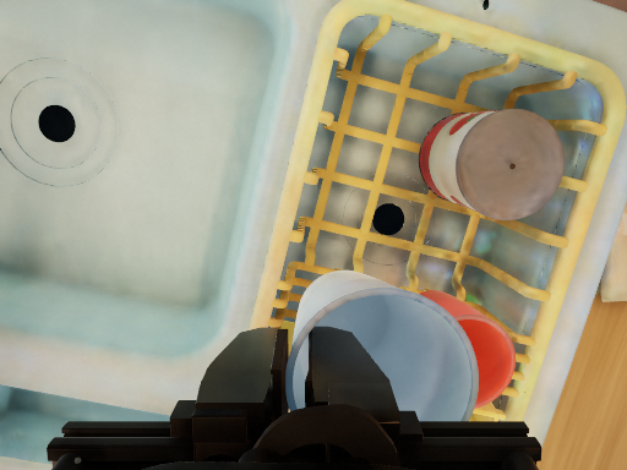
I'm trying to tell which is farther from the camera, the spot at (x=348, y=47) or the yellow dish rack at (x=476, y=36).
(a) the yellow dish rack at (x=476, y=36) (b) the spot at (x=348, y=47)
b
I'm trying to tell which is farther from the camera, the spot at (x=418, y=263) or the tomato can at (x=503, y=156).
(a) the spot at (x=418, y=263) (b) the tomato can at (x=503, y=156)
a
I'm trying to tell which is farther from the camera, the spot at (x=462, y=460) or the spot at (x=447, y=417).
(a) the spot at (x=447, y=417) (b) the spot at (x=462, y=460)
a
I'm trying to tell which is farther from the camera, the spot at (x=271, y=207) or the spot at (x=43, y=258).
(a) the spot at (x=271, y=207) (b) the spot at (x=43, y=258)
b
What's the distance from my viewpoint to the spot at (x=311, y=247)?
(a) 42.7 cm (b) 28.6 cm (c) 63.9 cm
b
